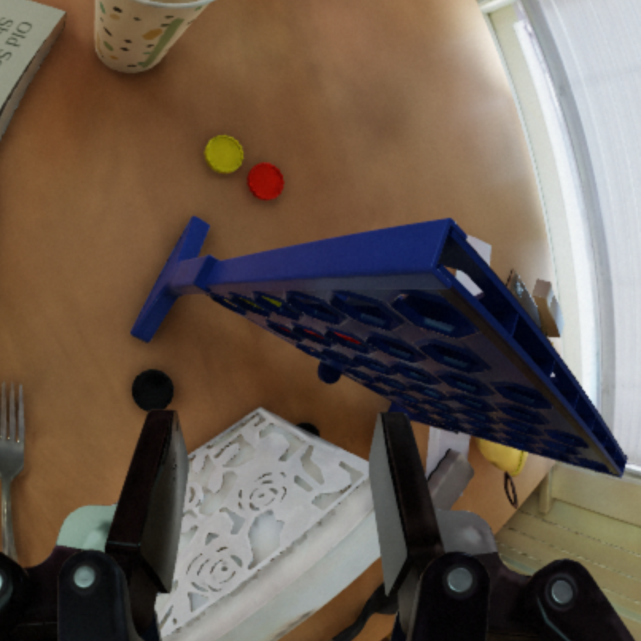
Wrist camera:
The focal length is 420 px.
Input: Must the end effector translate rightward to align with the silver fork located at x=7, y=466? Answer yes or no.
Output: no
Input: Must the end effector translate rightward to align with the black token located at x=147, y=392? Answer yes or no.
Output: no
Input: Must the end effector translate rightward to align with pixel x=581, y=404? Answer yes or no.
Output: yes
